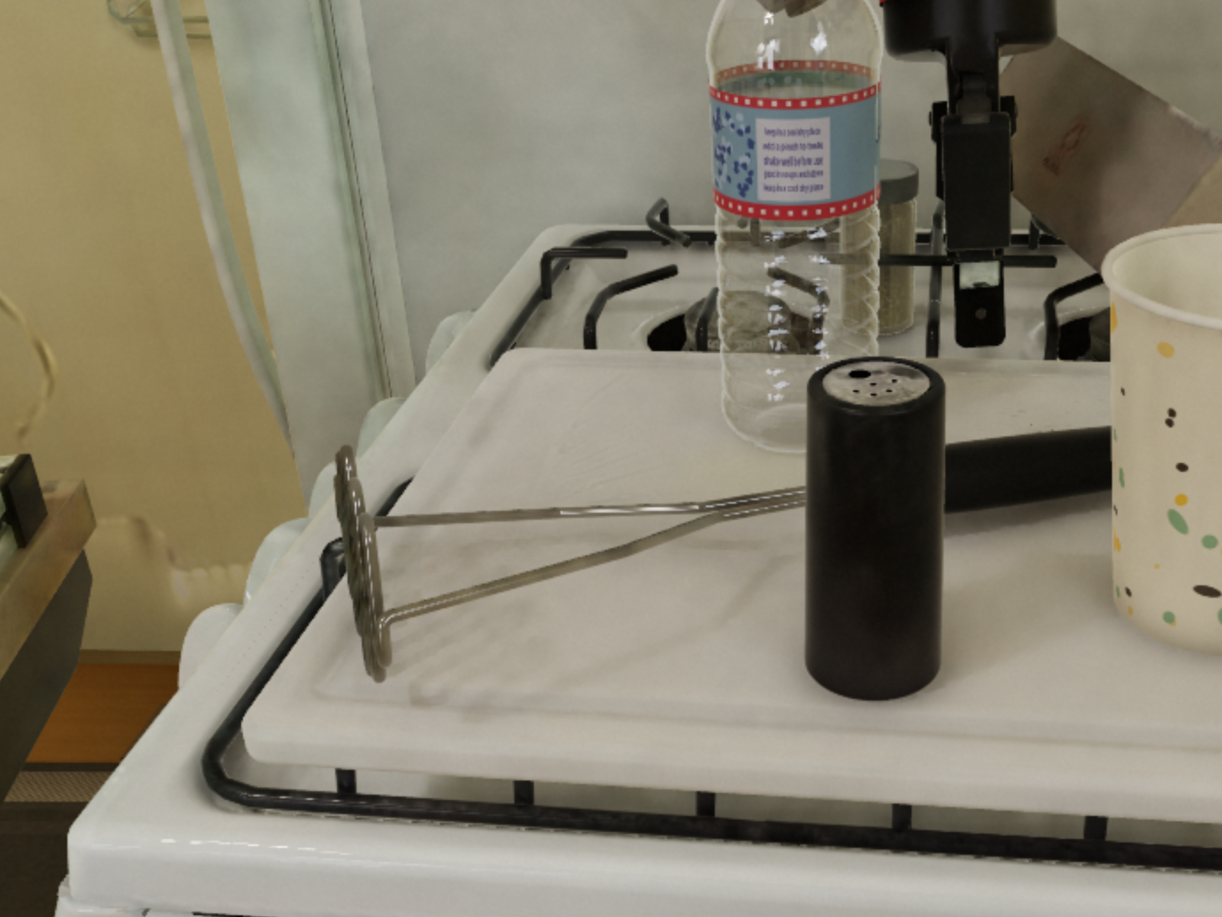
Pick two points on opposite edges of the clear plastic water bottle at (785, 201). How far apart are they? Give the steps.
Physical size: about 5.9 cm
Edge pixels: (715, 201), (877, 201)
Apparent size = 877 - 715 = 162 px
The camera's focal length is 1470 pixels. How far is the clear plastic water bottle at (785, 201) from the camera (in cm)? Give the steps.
Distance from the camera = focal length * physical size / apparent size = 1470 * 5.9 / 162 = 53.5 cm
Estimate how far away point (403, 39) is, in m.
0.965
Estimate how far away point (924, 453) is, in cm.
39.3
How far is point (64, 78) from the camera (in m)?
1.818
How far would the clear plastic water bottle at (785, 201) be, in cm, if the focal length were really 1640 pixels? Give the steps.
Distance from the camera = focal length * physical size / apparent size = 1640 * 5.9 / 162 = 59.7 cm
